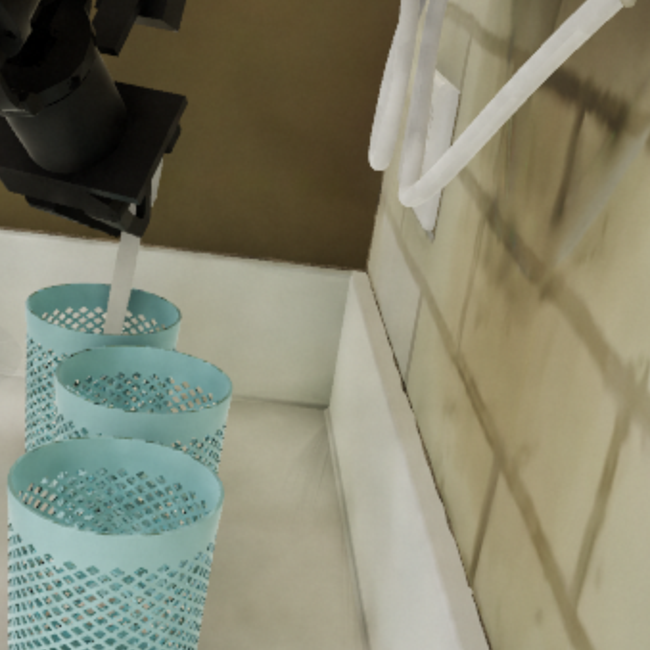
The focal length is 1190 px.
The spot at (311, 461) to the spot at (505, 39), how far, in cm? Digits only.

35.5

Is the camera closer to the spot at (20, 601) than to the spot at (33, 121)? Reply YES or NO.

YES.

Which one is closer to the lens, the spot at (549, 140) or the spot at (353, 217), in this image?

spot at (549, 140)

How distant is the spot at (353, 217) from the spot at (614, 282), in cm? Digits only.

51.3

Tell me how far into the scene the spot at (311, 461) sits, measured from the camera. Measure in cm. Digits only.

80.6

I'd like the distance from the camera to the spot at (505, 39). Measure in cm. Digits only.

53.8

